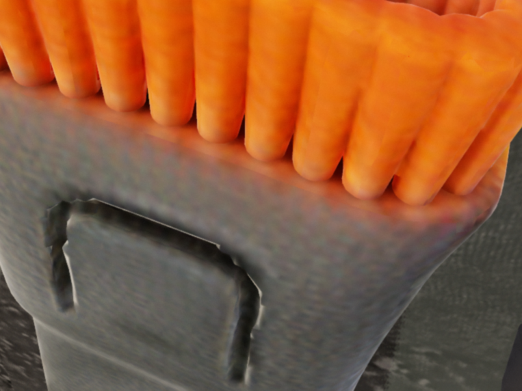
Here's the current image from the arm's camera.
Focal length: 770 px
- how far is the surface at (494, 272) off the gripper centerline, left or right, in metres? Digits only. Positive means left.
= -0.071
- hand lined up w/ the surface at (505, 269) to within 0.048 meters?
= no
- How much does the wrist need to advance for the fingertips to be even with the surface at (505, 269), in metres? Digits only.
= 0.079
